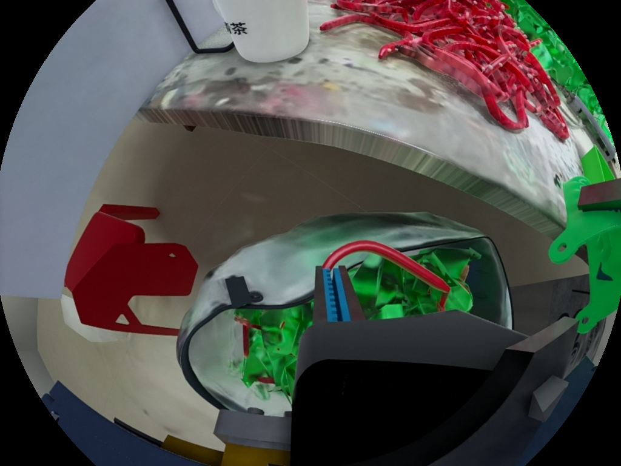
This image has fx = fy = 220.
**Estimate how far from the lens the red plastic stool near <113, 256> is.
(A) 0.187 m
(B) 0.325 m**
B

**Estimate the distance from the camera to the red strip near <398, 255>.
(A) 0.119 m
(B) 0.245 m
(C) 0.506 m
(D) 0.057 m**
A

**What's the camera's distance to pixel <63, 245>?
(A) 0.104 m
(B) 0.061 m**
A

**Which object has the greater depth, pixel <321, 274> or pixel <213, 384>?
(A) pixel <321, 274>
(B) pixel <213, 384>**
B

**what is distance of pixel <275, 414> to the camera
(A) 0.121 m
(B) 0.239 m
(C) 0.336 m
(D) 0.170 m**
B

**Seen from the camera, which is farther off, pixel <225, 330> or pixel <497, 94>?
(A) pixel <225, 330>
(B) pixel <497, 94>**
A

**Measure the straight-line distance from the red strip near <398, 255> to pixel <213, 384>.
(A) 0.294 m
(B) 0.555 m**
A

